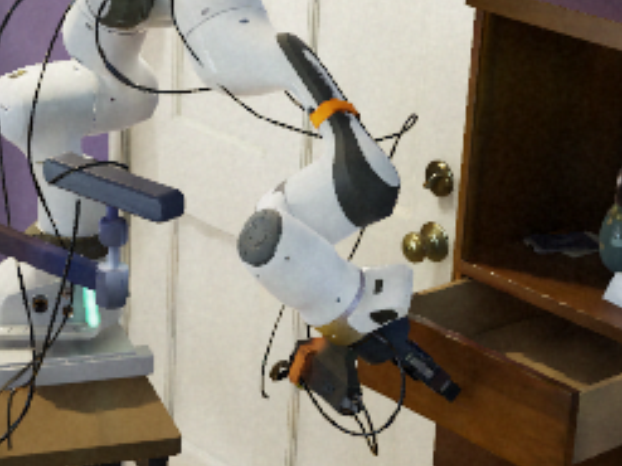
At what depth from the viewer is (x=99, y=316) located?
8.855 feet

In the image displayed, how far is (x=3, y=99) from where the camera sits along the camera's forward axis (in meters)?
2.55

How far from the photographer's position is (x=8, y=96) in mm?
2548

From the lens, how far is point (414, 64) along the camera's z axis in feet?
10.15

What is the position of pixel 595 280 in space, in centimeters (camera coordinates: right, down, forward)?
(37.3, 6.3, 244.8)

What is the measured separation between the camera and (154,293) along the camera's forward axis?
3754 mm

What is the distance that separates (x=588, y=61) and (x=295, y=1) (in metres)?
0.83

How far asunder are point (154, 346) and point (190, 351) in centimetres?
9.7

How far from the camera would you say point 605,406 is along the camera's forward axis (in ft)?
7.29

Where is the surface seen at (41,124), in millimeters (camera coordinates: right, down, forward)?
(-373, -150, 2561)

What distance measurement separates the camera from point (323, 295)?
210.9 centimetres

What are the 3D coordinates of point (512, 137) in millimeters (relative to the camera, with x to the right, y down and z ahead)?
(269, -128, 2489)

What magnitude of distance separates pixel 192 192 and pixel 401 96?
0.61m

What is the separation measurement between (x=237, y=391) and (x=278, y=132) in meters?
0.57

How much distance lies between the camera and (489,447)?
7.438ft

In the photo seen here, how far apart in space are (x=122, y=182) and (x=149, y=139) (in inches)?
71.81

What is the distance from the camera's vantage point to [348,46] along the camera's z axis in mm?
3202
